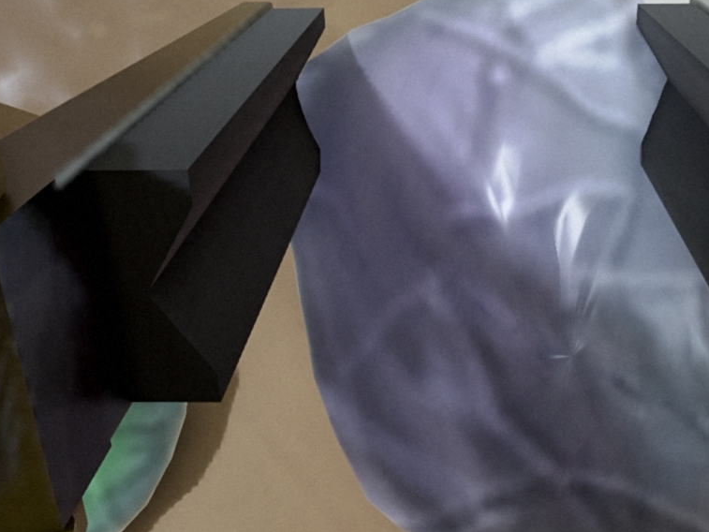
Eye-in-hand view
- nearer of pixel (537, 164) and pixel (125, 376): pixel (125, 376)
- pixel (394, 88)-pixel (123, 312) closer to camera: pixel (123, 312)
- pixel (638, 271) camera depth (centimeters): 12
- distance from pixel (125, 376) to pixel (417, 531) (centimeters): 7
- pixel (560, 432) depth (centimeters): 12
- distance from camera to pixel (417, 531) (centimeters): 13
